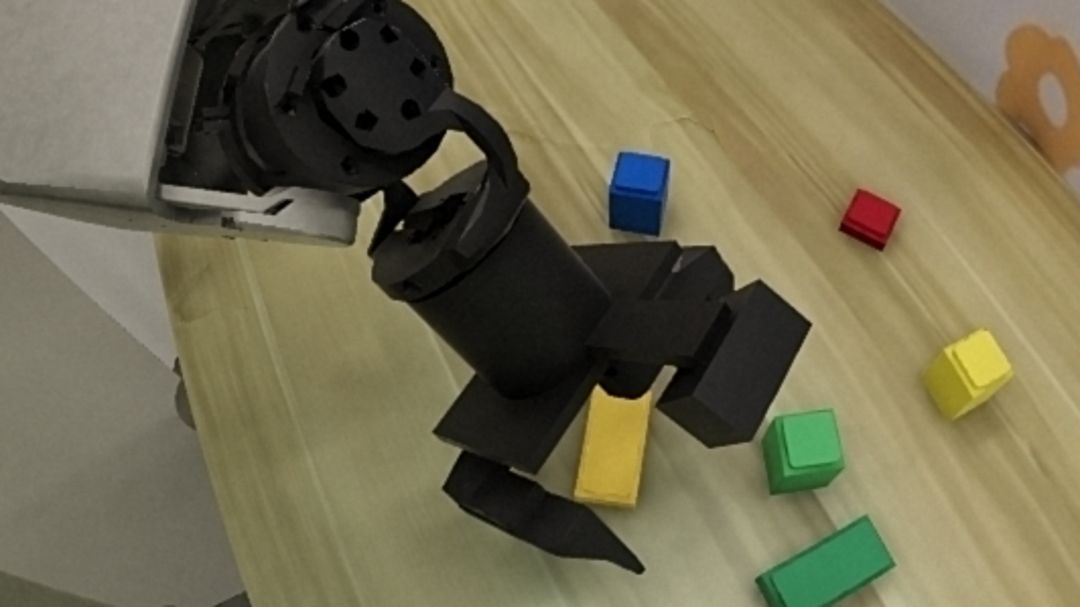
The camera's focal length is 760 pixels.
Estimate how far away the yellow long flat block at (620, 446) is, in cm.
39.9
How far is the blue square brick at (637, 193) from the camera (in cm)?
47.7
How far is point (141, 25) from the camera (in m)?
0.207
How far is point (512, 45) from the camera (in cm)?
57.1
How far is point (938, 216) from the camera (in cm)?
45.8
